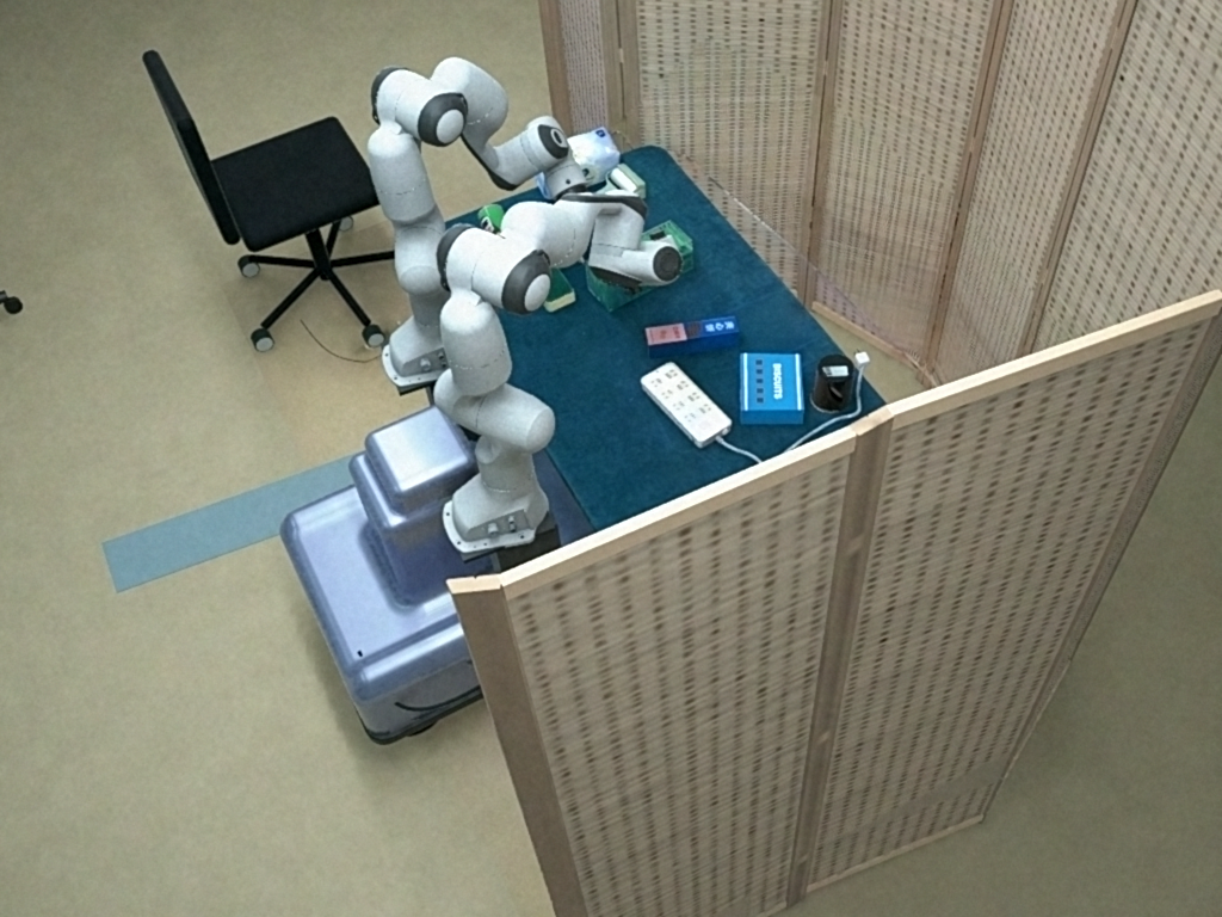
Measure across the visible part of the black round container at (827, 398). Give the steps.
Actual span ≈ 13.0 cm
Opposite edges: (829, 412), (837, 354)
Span in pixels = √((837 − 829)² + (412 − 354)²) = 59 px
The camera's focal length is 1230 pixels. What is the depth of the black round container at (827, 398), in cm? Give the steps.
Depth = focal length × actual span ÷ span in pixels = 1230 × 13.0 ÷ 59 = 271.0 cm
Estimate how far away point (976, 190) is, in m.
3.070
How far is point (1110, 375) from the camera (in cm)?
156.7
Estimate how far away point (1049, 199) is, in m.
2.654
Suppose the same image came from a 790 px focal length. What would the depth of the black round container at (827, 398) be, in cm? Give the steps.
Depth = focal length × actual span ÷ span in pixels = 790 × 13.0 ÷ 59 = 174.1 cm
